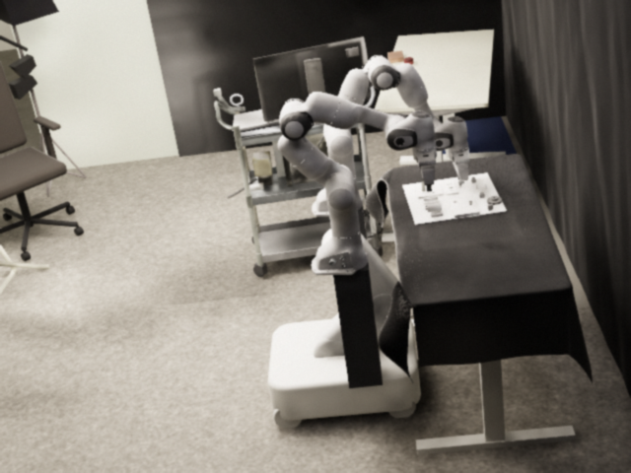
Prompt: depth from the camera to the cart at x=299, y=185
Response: 554 cm

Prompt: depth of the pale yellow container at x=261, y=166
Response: 552 cm

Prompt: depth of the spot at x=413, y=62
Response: 591 cm

